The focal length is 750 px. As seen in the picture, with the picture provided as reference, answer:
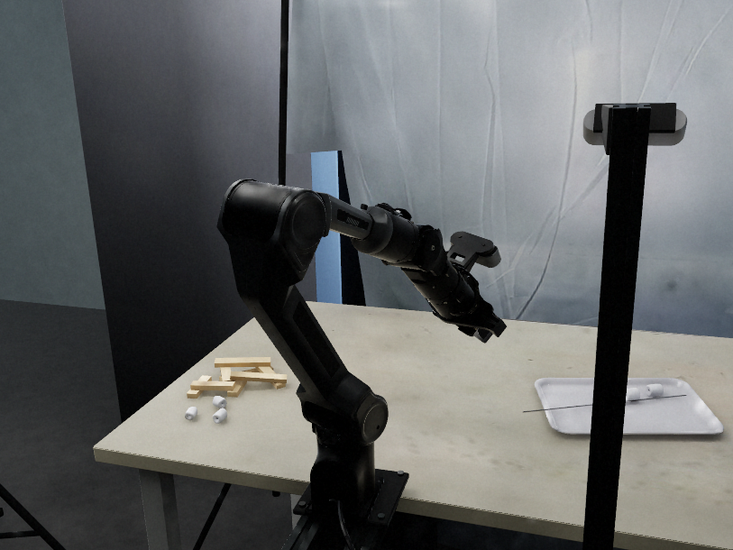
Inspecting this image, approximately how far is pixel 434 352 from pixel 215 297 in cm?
102.1

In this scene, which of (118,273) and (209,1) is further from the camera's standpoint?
(118,273)

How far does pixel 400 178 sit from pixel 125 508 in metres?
1.300

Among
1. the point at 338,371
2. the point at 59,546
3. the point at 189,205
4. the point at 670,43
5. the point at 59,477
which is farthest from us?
the point at 59,477

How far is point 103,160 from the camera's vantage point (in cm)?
223.5

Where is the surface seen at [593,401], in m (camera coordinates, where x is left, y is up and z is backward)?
(-0.220, -0.123, -0.721)

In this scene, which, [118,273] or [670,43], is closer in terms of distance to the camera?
[670,43]

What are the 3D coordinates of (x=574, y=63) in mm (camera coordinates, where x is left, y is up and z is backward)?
(-425, 431, -1542)

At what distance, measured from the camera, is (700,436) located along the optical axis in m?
1.120

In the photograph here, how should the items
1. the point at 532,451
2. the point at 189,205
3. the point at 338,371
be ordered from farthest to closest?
1. the point at 189,205
2. the point at 532,451
3. the point at 338,371

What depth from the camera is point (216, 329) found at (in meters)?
2.303

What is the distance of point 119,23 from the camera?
2.092 meters

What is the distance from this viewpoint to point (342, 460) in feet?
2.890

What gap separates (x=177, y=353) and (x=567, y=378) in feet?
4.727

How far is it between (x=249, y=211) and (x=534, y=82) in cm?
102.5

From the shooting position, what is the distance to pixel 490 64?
5.245ft

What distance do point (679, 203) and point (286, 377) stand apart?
89.1cm

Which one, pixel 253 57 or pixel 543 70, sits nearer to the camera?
pixel 543 70

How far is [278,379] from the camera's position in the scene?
1.298 meters

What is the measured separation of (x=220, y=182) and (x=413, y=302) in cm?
69.3

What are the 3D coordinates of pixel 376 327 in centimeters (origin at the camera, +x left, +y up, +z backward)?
(-2.1, -11.1, -157.0)

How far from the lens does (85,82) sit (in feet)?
7.133

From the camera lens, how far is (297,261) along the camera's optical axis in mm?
728
